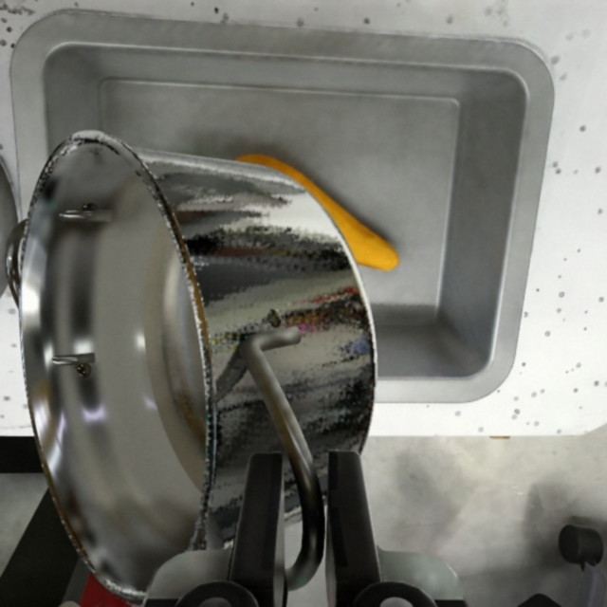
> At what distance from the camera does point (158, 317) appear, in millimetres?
Somewhere near 252 mm.
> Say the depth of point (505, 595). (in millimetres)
Close to 1102 mm.
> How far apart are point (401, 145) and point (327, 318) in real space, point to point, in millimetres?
~240 mm
